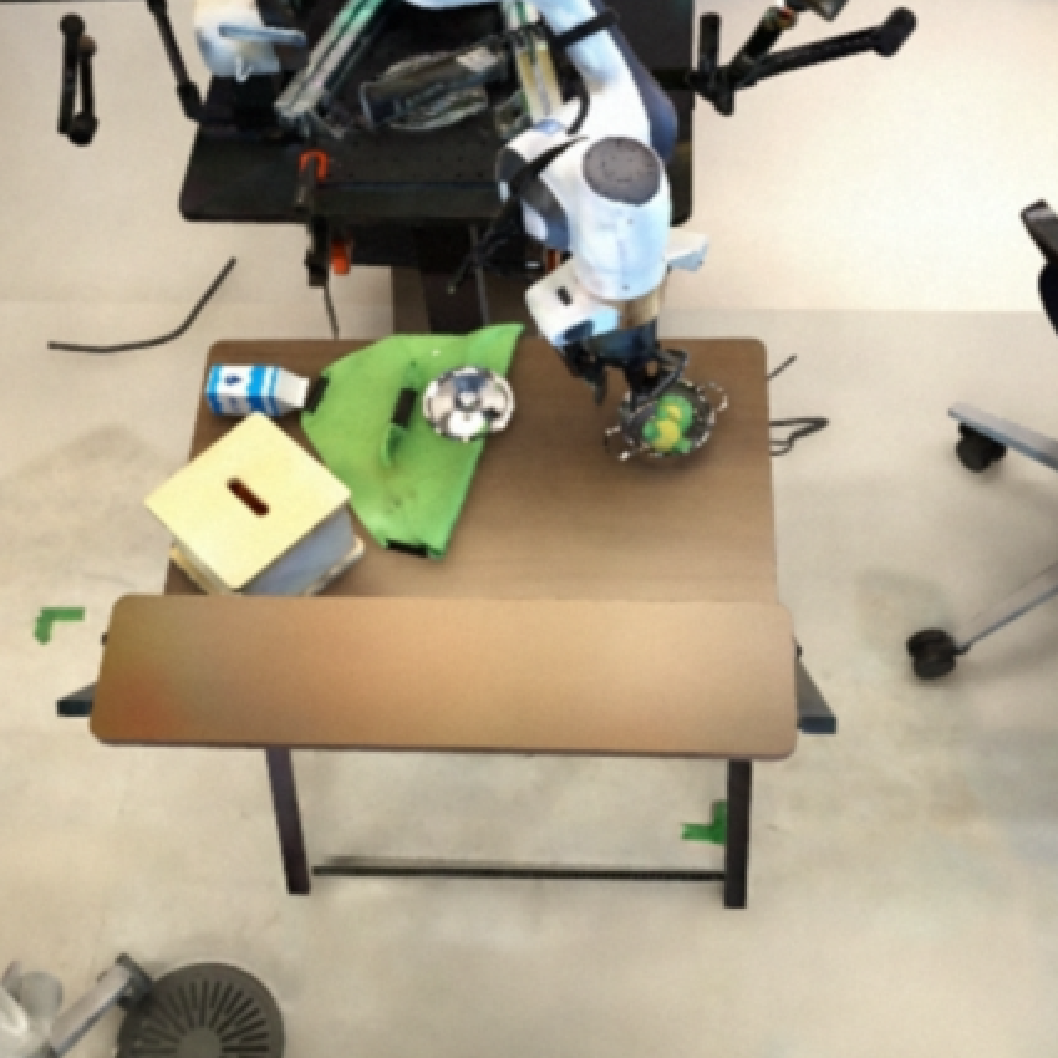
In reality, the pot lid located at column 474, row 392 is 0.3 ft wide.
